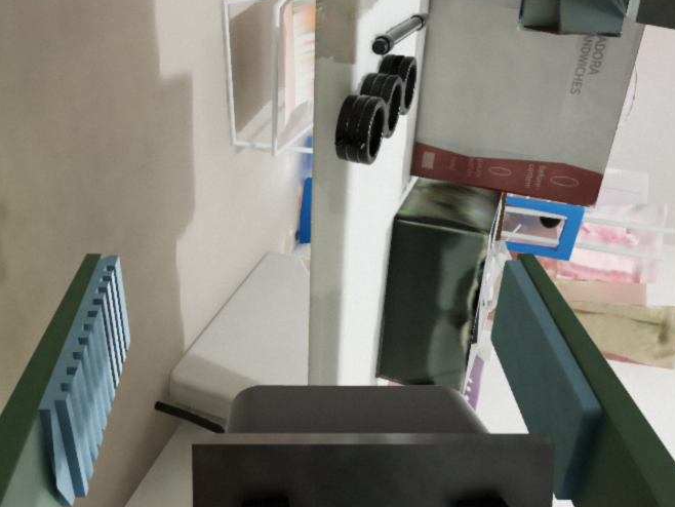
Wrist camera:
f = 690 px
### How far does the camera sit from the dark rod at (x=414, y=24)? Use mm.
741 mm

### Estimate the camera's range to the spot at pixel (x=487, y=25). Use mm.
839 mm

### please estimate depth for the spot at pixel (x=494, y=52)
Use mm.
852 mm

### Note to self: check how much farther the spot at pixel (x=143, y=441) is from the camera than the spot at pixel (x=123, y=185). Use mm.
366 mm

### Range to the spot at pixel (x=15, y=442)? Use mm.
104 mm

